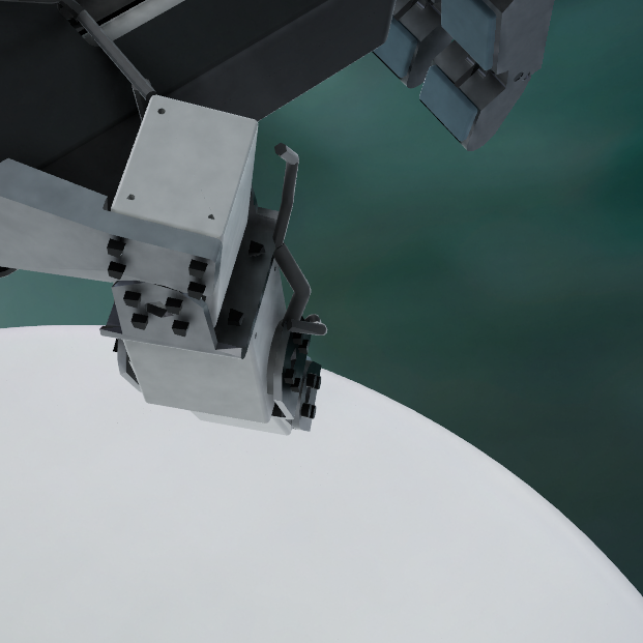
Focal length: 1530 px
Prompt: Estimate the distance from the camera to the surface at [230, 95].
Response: 0.348 m.

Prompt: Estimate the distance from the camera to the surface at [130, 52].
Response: 0.332 m.

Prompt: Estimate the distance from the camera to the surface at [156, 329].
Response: 0.330 m.

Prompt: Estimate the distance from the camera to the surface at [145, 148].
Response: 0.308 m.

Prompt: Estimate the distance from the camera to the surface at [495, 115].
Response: 0.494 m.

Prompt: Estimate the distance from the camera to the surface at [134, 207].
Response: 0.301 m.

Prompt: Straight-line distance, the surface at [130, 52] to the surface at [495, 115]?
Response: 0.189 m.

